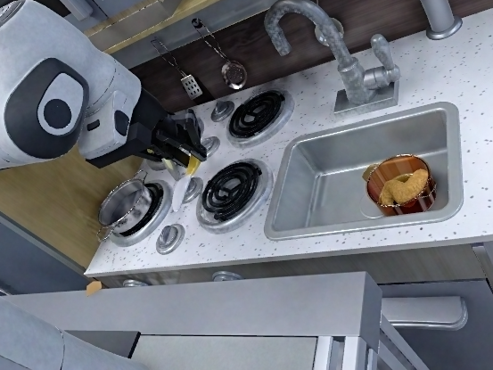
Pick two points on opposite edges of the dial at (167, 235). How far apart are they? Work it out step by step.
Real size ≈ 3.5 cm
Edge pixels: (162, 247), (172, 226)
Size in pixels = √((172 - 162)² + (247 - 226)²) = 23 px
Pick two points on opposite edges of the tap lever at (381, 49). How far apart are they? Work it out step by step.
Real size ≈ 5.7 cm
Edge pixels: (374, 34), (392, 70)
Size in pixels = √((392 - 374)² + (70 - 34)²) = 40 px
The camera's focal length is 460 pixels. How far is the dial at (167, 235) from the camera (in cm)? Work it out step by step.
Distance = focal length · real size / size in pixels = 460 · 3.5 / 23 = 70.0 cm
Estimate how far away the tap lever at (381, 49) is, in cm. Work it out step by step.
Distance = focal length · real size / size in pixels = 460 · 5.7 / 40 = 65.5 cm
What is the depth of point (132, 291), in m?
0.570
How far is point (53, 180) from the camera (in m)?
0.765
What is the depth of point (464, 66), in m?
0.628
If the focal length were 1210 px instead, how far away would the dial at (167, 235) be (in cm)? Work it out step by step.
Distance = focal length · real size / size in pixels = 1210 · 3.5 / 23 = 184.1 cm
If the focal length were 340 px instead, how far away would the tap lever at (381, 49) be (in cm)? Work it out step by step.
Distance = focal length · real size / size in pixels = 340 · 5.7 / 40 = 48.5 cm
